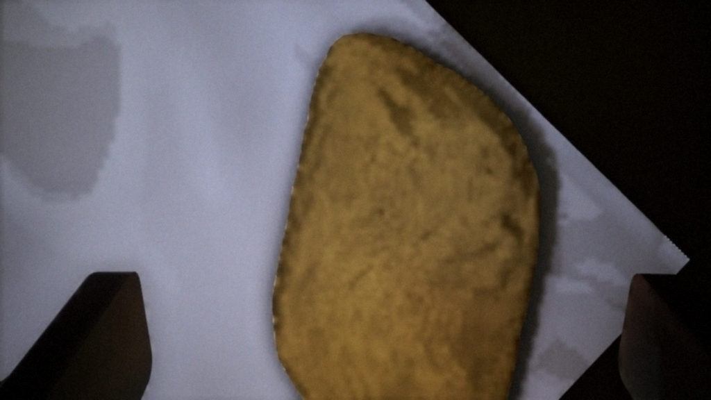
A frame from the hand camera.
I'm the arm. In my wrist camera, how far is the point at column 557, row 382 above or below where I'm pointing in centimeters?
You need 4 cm down.

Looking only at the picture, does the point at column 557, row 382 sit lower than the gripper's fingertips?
Yes.

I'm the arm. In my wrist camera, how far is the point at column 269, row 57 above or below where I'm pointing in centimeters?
You need 3 cm up.

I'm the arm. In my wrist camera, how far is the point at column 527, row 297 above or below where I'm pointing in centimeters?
You need 2 cm down.

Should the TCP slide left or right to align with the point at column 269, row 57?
I'm going with left.

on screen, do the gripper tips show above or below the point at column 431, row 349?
In the 2D image, the gripper tips are above the point at column 431, row 349.

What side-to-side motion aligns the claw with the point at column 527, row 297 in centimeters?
Close to 4 cm right.

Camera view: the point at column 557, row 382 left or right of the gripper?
Right for the point at column 557, row 382.

